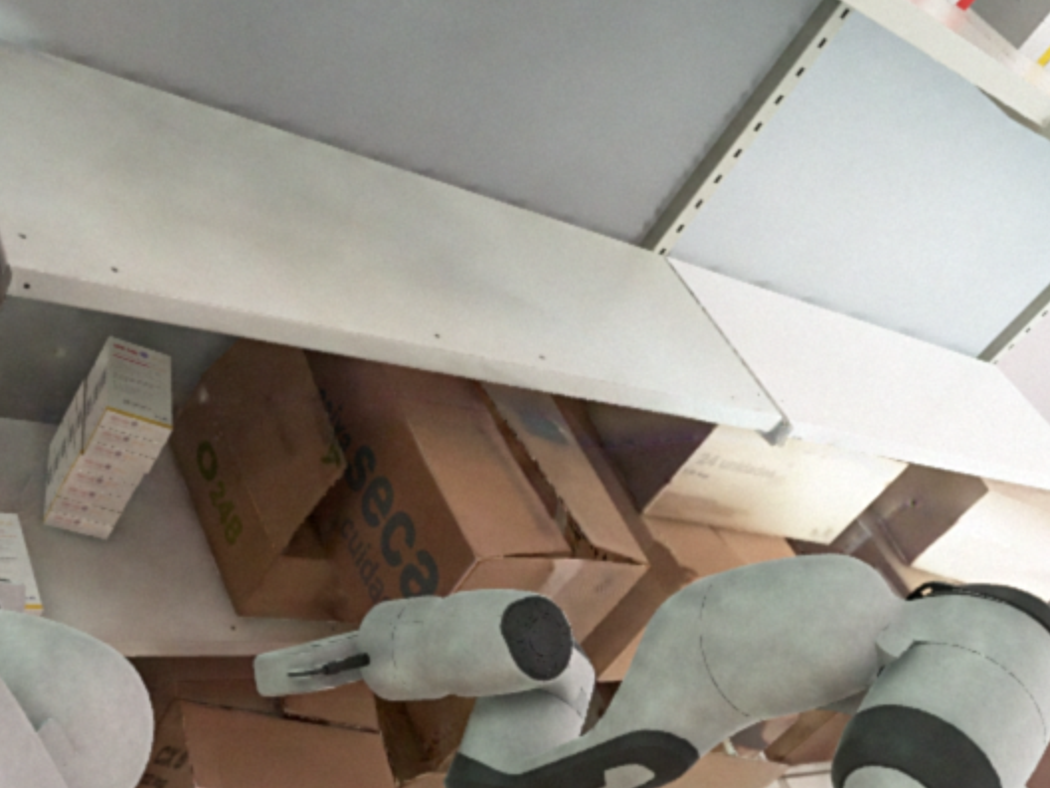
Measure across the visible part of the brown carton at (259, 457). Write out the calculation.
Physical size ≈ 34.3 cm
Edge pixels: (221, 356), (321, 620)
Size in the image = √((321 - 221)² + (620 - 356)²) = 282 px
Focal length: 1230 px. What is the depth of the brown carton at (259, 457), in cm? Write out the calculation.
Distance from the camera = focal length × physical size / size in the image = 1230 × 34.3 / 282 = 149.6 cm
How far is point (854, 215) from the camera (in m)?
1.84
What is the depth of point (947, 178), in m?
1.87
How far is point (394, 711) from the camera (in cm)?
210.6
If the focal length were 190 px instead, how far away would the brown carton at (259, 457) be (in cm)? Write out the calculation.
Distance from the camera = focal length × physical size / size in the image = 190 × 34.3 / 282 = 23.1 cm
